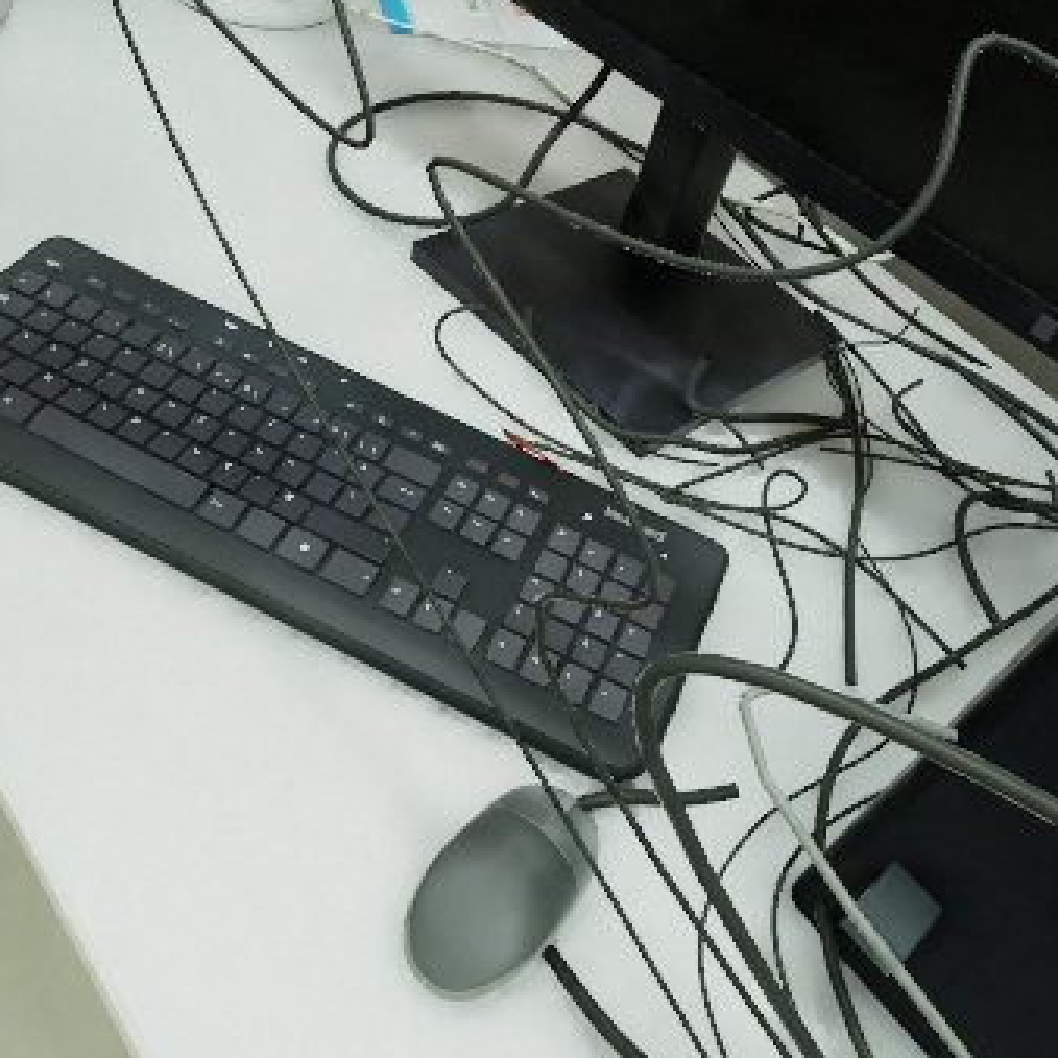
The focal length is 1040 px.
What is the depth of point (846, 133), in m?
0.560
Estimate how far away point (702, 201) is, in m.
0.779
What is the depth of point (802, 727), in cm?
56.4
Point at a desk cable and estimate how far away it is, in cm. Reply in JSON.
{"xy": [367, 111], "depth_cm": 28.9}
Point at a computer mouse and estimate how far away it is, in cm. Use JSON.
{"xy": [493, 931], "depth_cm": 41.8}
